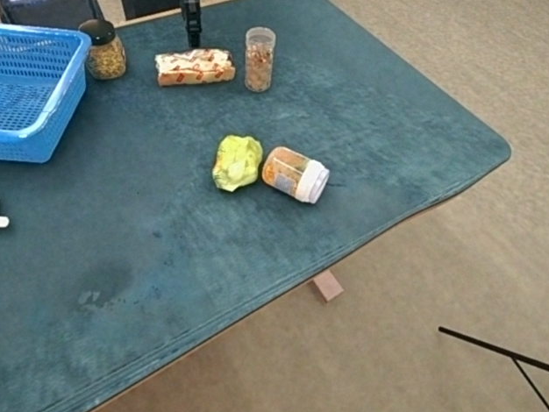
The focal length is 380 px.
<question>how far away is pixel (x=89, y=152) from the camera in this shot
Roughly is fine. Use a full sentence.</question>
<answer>From where the picture was taken, pixel (x=89, y=152) is about 65 cm away.</answer>
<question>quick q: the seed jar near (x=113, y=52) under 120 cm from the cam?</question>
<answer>yes</answer>
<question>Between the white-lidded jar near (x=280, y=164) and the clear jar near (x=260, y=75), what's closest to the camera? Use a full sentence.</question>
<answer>The white-lidded jar near (x=280, y=164) and the clear jar near (x=260, y=75) differ in depth, and the closer of them is the white-lidded jar.</answer>
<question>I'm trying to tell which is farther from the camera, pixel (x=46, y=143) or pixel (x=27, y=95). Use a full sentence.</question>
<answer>Of pixel (x=46, y=143) and pixel (x=27, y=95), the one sitting further away is pixel (x=27, y=95).</answer>
